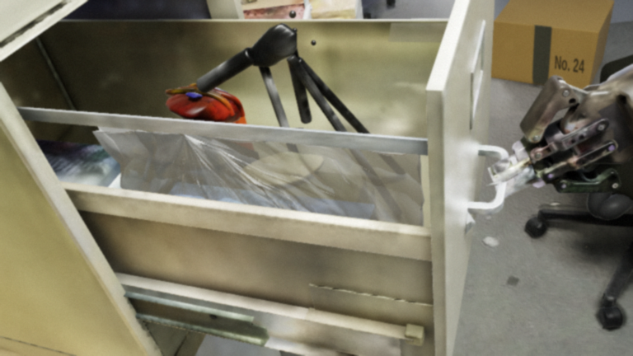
Estimate the camera's range to the surface at (250, 250). No need to be exact.
Answer:
About 47 cm.
The surface at (407, 272) is how far from the camera? No need to be exact.
Answer:
About 42 cm.
What is the depth value of the black jointed rod located at (267, 45)? No need to be exact.
Answer:
About 51 cm.
Which one is more distant from the lens: the surface at (78, 137) or the surface at (97, 219)?
Answer:
The surface at (78, 137).
Can you tell me which is farther away, the surface at (163, 49) or the surface at (110, 173)?
Answer:
The surface at (163, 49).
In the actual world, the surface at (163, 49) is how far from the black jointed rod located at (267, 45)? No need to be exact.
Answer:
About 32 cm.
What is the distance between the camera and the surface at (542, 124)? No need to be exact.
Answer:
About 49 cm.
